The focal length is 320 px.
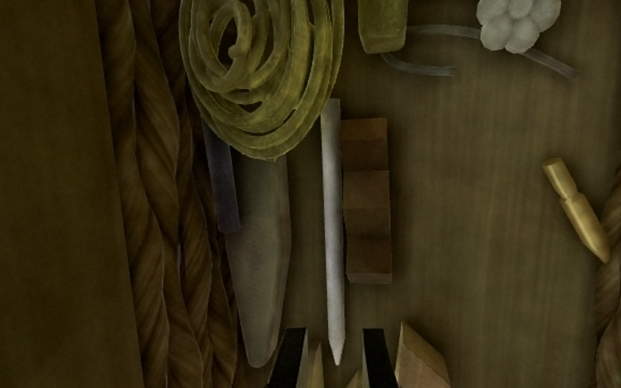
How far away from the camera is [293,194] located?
0.518ft

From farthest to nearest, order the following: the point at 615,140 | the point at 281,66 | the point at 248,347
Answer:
the point at 248,347, the point at 615,140, the point at 281,66

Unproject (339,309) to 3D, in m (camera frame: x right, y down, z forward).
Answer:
(0.016, 0.056, 0.151)

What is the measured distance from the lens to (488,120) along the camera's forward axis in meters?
0.131

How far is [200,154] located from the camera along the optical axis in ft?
0.472

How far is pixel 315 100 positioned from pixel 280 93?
0.43 inches

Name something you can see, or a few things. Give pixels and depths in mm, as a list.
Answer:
- golden pointed cylinder [562,181]: 120 mm
- coiled yellow cord [292,71]: 97 mm
- white flower [536,5]: 107 mm
- dark narrow stick [226,211]: 140 mm
- white pen [337,333]: 152 mm

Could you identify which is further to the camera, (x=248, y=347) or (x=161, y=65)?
(x=248, y=347)

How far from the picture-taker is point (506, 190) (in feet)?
0.432

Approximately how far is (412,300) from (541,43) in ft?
0.400

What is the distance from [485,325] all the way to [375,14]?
0.458ft

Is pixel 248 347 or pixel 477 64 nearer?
pixel 477 64

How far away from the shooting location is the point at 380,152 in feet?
0.429

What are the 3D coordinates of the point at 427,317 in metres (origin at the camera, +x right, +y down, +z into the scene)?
(0.058, 0.061, 0.147)

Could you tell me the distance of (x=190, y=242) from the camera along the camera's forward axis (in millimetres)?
135

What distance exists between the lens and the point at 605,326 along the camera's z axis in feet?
0.402

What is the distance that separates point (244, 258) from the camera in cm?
15.2

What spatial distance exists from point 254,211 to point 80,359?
0.077m
